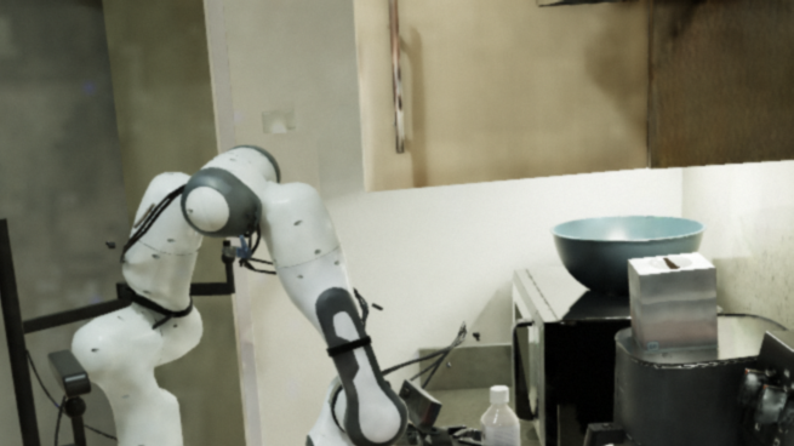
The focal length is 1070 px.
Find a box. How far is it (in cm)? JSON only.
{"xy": [669, 325], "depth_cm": 164.9}
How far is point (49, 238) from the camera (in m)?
3.056
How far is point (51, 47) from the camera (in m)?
2.989
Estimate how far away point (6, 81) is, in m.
2.888
